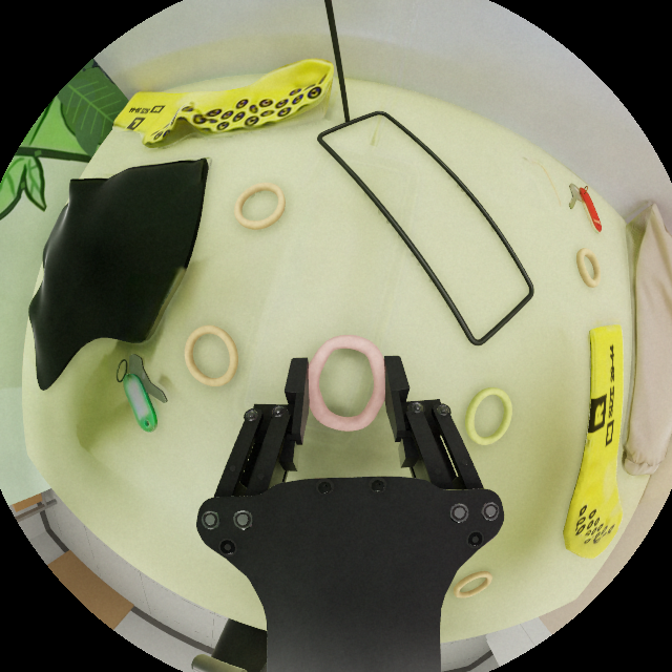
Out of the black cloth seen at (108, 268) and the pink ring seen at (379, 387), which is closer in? The pink ring
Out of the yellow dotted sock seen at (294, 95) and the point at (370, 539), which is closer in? The point at (370, 539)
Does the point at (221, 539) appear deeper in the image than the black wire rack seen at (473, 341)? No
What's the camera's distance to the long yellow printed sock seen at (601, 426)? 5.3 inches
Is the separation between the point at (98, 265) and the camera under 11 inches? Yes
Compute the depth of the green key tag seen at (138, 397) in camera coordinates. 5.8 inches
